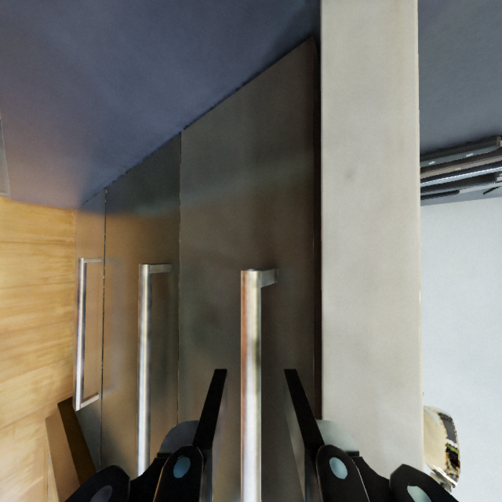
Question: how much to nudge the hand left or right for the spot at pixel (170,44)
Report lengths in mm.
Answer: 64 to the left

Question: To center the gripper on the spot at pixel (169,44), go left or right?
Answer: left

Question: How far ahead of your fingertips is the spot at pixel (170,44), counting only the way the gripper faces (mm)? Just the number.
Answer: 28

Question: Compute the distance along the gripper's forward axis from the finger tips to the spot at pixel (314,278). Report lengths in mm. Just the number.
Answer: 16

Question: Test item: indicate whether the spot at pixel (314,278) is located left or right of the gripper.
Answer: right

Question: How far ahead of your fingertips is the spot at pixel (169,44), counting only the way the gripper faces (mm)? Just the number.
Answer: 28

